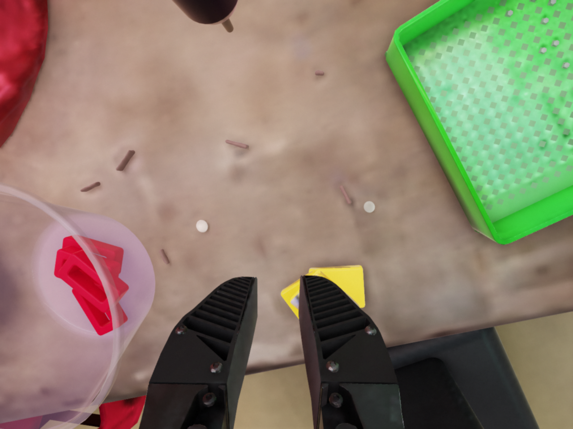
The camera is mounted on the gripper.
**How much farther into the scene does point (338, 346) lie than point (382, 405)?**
0.023 meters behind.

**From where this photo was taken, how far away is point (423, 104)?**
0.172 meters from the camera.

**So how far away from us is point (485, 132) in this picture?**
0.191 meters, roughly.

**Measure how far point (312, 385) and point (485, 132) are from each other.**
Looks like 0.187 meters.

